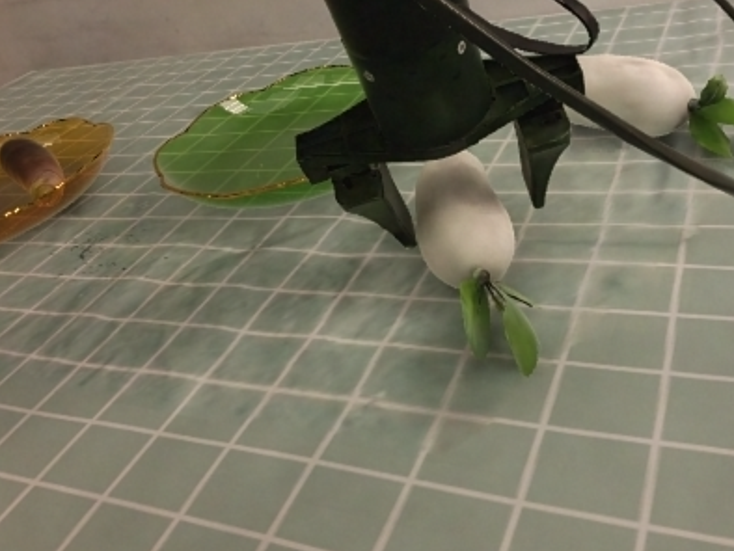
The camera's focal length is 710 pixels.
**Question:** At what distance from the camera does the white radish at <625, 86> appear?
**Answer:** about 46.4 centimeters

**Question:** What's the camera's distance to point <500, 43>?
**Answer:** about 14.3 centimeters

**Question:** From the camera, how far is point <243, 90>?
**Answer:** about 83.0 centimeters

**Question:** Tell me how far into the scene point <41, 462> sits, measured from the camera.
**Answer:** about 38.5 centimeters

